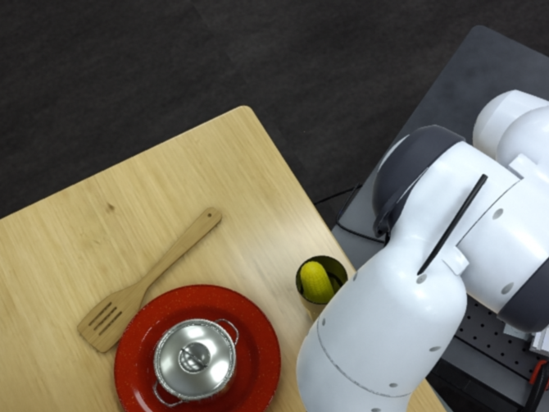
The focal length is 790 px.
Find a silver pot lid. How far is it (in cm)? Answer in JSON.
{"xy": [192, 349], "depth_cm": 117.6}
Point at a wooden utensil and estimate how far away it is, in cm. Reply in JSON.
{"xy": [124, 300], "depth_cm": 127.2}
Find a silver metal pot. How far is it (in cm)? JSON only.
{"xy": [209, 400], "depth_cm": 118.1}
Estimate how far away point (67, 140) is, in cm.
239.2
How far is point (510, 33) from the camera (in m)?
2.46
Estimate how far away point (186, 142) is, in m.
1.40
